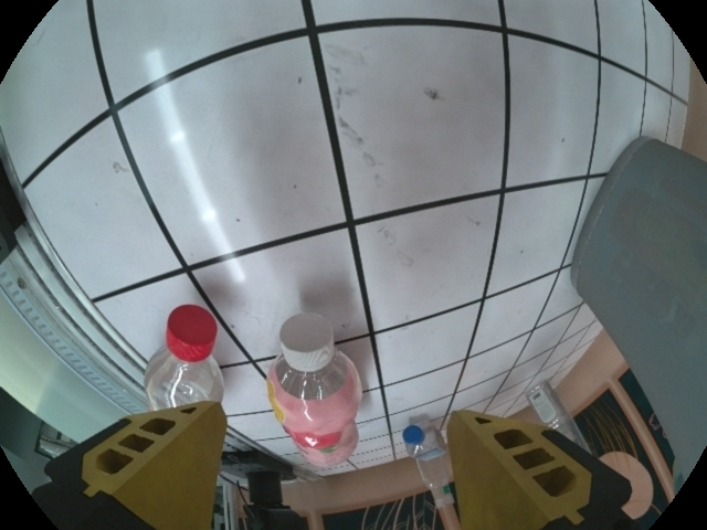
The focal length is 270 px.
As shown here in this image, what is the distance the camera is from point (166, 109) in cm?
8.9

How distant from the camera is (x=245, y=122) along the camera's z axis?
104 mm

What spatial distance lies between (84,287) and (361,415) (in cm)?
32.9

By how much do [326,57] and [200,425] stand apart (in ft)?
0.491

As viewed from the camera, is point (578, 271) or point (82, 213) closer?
point (82, 213)

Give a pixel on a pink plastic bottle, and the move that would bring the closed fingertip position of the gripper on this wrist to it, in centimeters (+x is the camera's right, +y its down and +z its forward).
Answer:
(330, 402), offset (-0.7, 2.5, 6.1)

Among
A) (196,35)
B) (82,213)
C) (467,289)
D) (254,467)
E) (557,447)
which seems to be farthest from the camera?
(254,467)

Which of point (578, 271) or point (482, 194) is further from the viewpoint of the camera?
point (578, 271)

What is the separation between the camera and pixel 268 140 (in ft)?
0.366

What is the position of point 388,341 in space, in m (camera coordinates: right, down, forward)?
(0.029, 0.064, 0.221)

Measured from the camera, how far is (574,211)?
17.8cm

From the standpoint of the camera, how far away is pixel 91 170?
0.091 meters

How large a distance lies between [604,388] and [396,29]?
81.0cm

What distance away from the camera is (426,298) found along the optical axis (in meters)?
0.197

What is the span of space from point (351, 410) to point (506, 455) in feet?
0.411

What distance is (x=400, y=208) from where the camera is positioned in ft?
0.483

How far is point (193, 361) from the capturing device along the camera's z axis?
0.413 ft

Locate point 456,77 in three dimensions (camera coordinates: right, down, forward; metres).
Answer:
(0.051, -0.093, 0.107)
